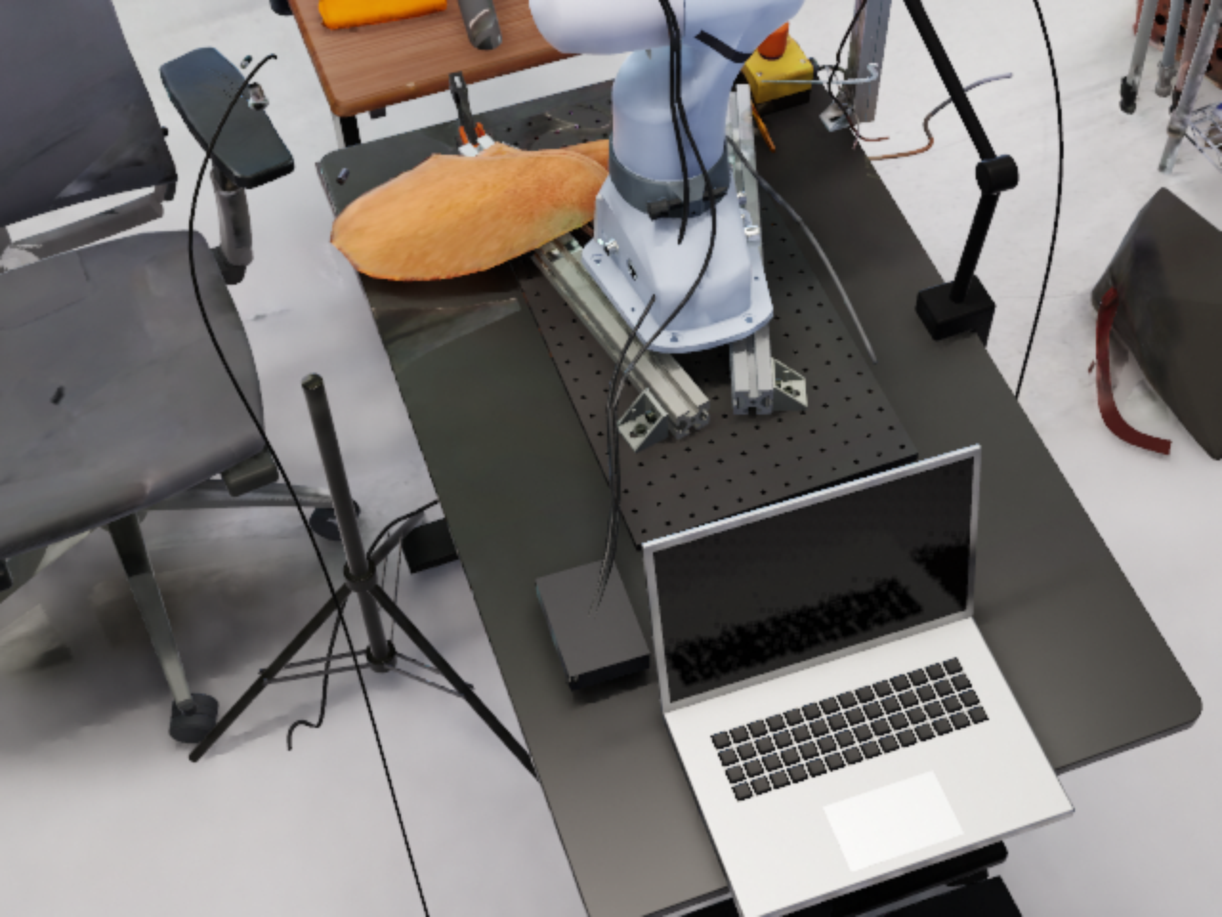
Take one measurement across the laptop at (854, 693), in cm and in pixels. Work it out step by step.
Physical size ~ 33.6 cm
Opposite edges: (796, 498), (907, 872)
Size in pixels = sqrt((907 - 796)**2 + (872 - 498)**2) = 390 px
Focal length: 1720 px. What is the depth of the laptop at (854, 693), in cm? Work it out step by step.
Distance = focal length * physical size / size in pixels = 1720 * 33.6 / 390 = 148.2 cm
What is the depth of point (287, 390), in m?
2.77
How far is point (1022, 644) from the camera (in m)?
1.62
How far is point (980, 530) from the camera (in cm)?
169.2
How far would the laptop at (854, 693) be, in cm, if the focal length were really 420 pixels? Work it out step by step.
Distance = focal length * physical size / size in pixels = 420 * 33.6 / 390 = 36.2 cm
